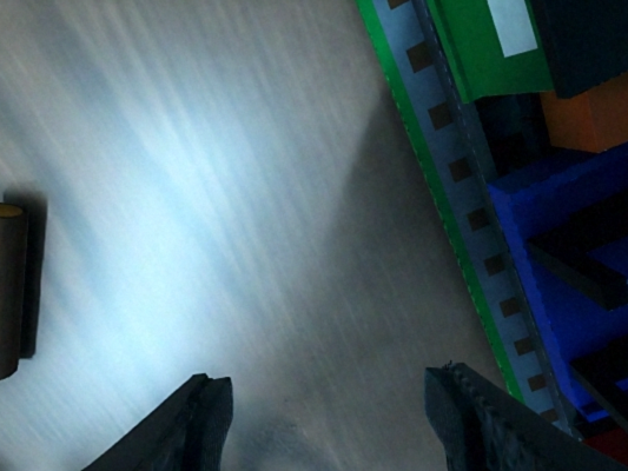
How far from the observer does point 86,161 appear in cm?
16.5

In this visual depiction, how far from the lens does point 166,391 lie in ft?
0.665

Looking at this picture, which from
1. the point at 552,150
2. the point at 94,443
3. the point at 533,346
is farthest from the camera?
the point at 94,443

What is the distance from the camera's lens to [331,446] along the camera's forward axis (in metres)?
0.214

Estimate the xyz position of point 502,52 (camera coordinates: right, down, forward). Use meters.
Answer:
(0.044, -0.043, 0.089)

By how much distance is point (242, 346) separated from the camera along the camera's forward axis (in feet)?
0.636

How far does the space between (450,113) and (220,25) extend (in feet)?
0.318

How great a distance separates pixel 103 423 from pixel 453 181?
22.0 cm

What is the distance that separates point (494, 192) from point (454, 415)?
77 mm

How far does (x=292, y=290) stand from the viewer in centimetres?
18.4

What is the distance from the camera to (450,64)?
116 mm

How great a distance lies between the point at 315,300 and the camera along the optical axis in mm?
185

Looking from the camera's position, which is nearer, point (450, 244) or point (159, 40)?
point (159, 40)

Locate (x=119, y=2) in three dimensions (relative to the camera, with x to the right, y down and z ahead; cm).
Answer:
(-7.4, -8.9, 14.6)

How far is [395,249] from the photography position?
0.177 meters

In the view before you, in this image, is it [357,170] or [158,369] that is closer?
[357,170]

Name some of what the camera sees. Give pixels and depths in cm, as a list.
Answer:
- log [1, 291]: 16.7 cm

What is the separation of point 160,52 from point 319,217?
0.304 feet
